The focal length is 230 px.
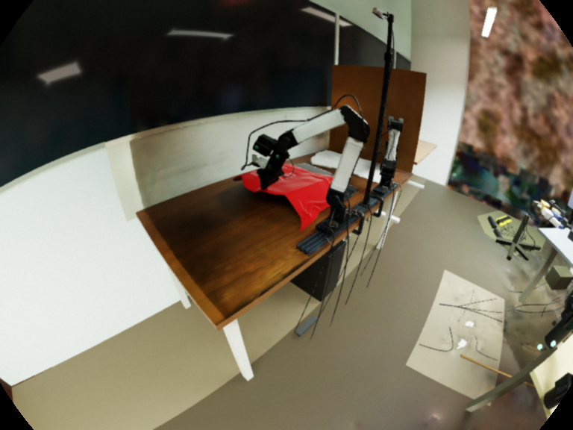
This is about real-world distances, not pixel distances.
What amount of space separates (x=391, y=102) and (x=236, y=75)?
1107 millimetres

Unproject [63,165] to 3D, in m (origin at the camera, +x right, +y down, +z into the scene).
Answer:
(-0.968, -0.216, 0.640)

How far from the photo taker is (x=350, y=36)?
1.653 meters

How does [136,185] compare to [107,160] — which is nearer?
[107,160]

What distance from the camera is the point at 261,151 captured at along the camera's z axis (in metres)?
0.799

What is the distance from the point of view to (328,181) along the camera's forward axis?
3.698ft

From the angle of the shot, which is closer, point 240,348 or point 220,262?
point 220,262

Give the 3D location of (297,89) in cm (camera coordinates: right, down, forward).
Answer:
(8.0, -92.1, 151.2)

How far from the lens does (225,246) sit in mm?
804

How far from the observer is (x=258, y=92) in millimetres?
1296

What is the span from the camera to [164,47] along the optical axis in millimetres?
783

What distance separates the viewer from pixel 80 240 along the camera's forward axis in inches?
31.52

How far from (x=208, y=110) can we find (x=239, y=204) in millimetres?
562

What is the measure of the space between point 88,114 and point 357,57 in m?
2.298

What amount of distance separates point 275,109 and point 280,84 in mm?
183

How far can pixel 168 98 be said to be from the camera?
3.045ft

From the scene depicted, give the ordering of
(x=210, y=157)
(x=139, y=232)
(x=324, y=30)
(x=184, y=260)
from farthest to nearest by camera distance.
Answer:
(x=324, y=30) > (x=210, y=157) > (x=139, y=232) > (x=184, y=260)
